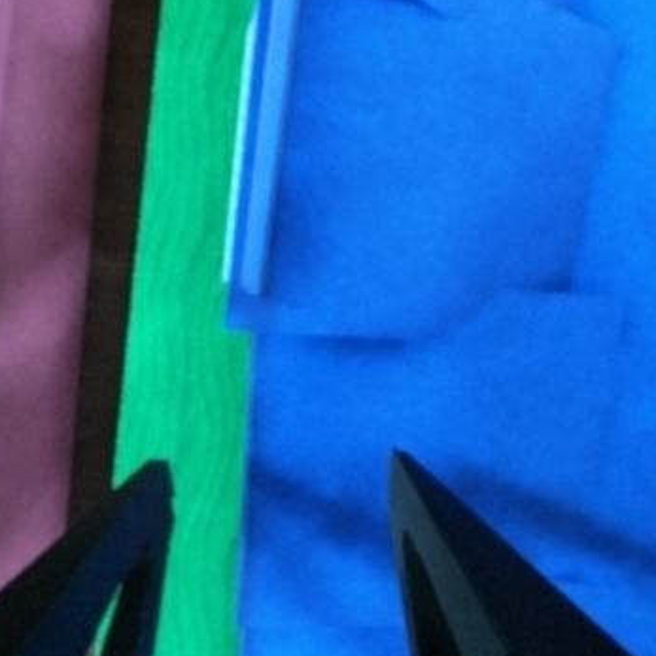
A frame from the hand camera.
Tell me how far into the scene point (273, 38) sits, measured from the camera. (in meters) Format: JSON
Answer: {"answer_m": 0.075}
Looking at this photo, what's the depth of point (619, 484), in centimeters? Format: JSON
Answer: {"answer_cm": 11.6}
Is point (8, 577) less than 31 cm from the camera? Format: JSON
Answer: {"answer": true}
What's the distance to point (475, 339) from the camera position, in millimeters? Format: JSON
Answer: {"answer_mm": 108}
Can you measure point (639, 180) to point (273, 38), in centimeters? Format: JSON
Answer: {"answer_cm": 9.4}
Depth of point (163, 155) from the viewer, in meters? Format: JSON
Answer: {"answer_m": 0.140}
